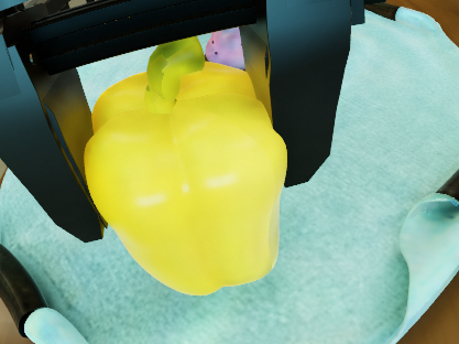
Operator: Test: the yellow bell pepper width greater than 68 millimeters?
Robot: no
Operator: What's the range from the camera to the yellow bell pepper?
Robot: ~75 millimeters
